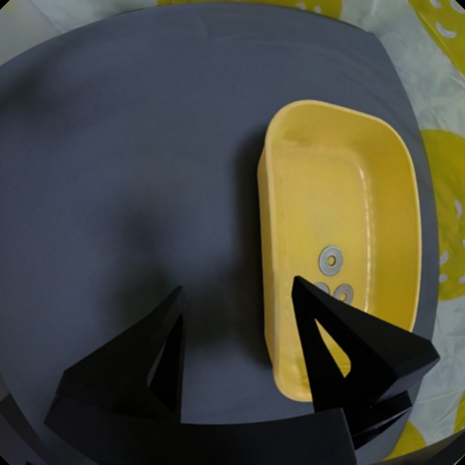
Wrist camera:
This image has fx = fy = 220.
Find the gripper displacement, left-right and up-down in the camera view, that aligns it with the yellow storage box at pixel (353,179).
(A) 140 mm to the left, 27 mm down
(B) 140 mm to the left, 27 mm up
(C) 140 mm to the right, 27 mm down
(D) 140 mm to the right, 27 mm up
(D)
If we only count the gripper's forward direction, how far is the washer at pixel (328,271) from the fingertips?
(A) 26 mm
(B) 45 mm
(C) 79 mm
(C)
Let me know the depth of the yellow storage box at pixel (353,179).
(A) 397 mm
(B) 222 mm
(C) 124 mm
(B)
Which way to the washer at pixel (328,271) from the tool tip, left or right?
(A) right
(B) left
(A)
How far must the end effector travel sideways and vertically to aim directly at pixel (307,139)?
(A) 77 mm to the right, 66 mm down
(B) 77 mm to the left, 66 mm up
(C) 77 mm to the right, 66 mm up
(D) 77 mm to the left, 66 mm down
(C)
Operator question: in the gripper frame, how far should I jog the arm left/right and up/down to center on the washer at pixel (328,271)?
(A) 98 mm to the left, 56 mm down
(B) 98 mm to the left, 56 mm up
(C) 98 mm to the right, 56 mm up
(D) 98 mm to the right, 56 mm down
(D)
